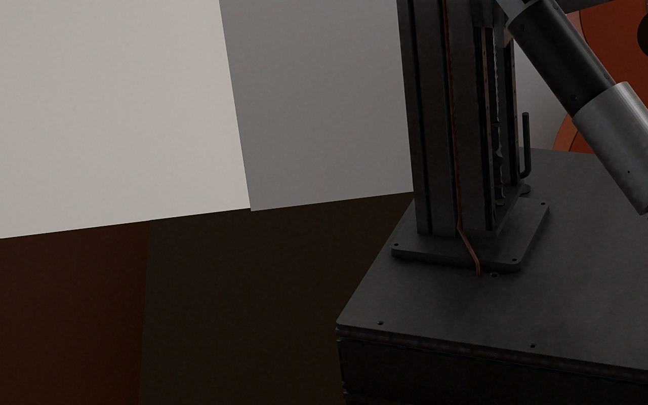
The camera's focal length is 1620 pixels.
Work out how far the point at 555,243 is from the camera's viewpoint. Use m. Answer in a sentence. The point at 555,243 sits about 2.27 m away.
Estimate the camera's range to the point at 468,264. Use m. Tell me briefly. Somewhere near 2.24 m.
How far does the point at 468,264 sit from the point at 497,52? Use m. Answer in a sentence. My estimate is 0.29 m.
From the camera, how far is the point at 549,319? Use m. Tell me briefly. 2.12 m or so.
The point at 573,306 — depth? Use m. Tell me briefly. Somewhere near 2.14 m.
Along the viewing direction, how far away is the point at 619,222? Use m. Answer in a sentence. Its depth is about 2.30 m.
